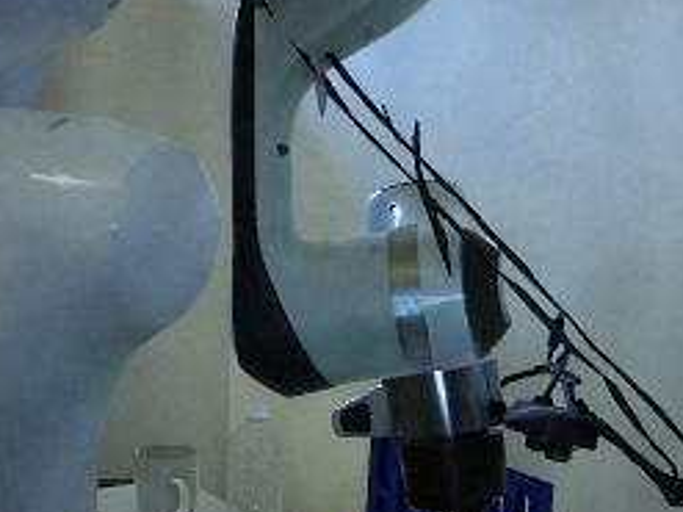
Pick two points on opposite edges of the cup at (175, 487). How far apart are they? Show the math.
Physical size: about 7.9 cm
Endpoints: (135, 487), (199, 487)
Size in the image = 199 - 135 = 64 px
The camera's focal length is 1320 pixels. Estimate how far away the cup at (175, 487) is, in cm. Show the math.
Distance from the camera = focal length * physical size / size in the image = 1320 * 7.9 / 64 = 162.9 cm
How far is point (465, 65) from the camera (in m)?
1.428
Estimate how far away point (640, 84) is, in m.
1.218
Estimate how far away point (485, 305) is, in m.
0.841
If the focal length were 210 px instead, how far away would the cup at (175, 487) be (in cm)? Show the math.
Distance from the camera = focal length * physical size / size in the image = 210 * 7.9 / 64 = 25.9 cm
